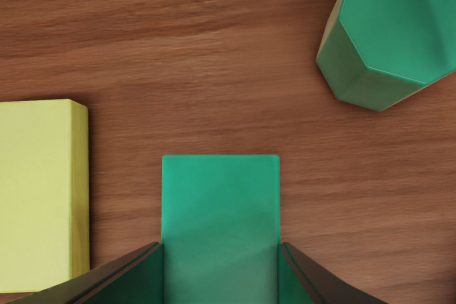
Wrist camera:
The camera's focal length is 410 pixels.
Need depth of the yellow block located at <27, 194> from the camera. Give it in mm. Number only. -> 130
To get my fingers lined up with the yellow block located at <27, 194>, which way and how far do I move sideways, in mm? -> 62 to the left
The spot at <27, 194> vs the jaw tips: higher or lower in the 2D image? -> higher
